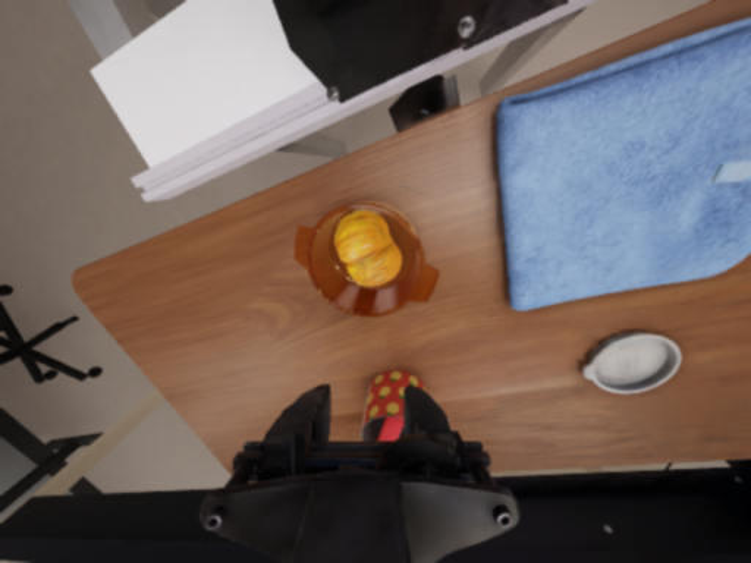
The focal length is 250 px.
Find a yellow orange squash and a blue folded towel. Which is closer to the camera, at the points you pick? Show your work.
Yellow orange squash: at (370, 254), depth ~ 18.7 cm
Blue folded towel: at (673, 113), depth ~ 14.5 cm
Depths: 14.5 < 18.7
Closer to the camera: blue folded towel
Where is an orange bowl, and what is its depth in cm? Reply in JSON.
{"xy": [405, 286], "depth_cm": 20.2}
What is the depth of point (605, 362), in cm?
22.9
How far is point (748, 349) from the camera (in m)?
0.207
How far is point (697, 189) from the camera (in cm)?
15.9
